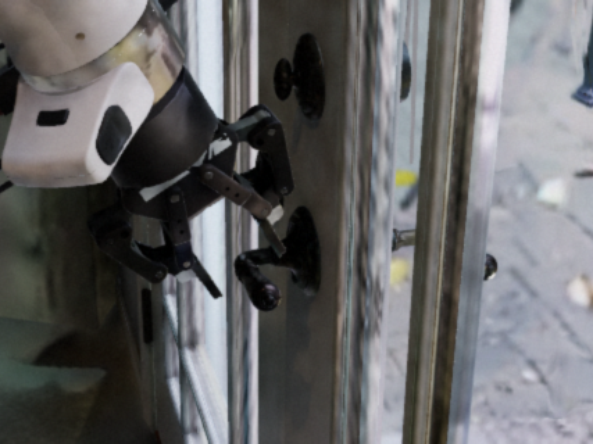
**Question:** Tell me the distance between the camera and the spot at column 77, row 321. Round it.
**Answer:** 2.5 m

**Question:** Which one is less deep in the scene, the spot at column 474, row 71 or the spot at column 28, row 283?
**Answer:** the spot at column 474, row 71

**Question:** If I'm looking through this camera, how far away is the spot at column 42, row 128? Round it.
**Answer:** 0.7 m

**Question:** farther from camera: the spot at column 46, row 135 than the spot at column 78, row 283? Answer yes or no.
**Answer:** no

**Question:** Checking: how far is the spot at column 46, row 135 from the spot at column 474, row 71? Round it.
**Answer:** 0.2 m

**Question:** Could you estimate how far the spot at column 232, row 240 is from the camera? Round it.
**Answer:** 1.3 m

